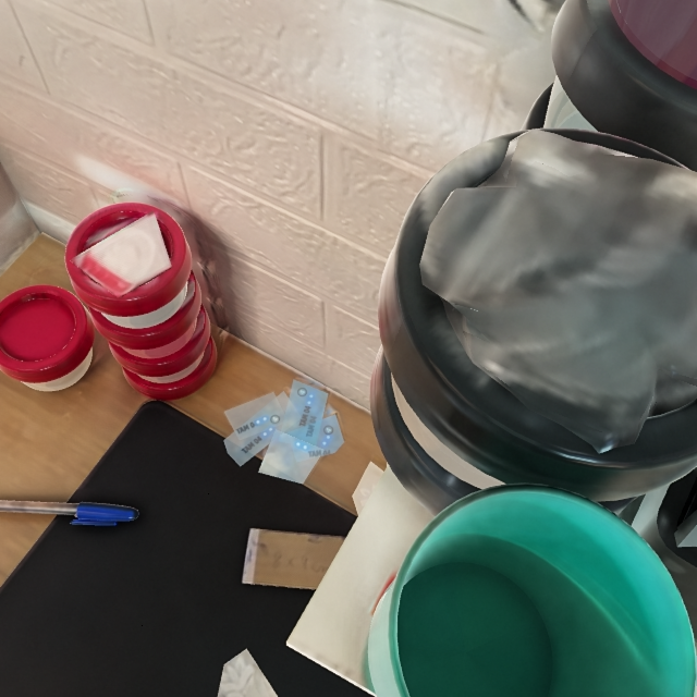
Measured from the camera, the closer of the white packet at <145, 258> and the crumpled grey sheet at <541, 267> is the crumpled grey sheet.
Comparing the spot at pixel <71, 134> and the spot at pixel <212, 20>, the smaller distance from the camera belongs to the spot at pixel <212, 20>.
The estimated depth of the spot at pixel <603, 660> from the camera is 16cm.
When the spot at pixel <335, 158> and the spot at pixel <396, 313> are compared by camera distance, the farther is the spot at pixel <335, 158>.
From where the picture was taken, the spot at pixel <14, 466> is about 55cm away.
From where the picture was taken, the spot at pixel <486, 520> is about 15cm away.
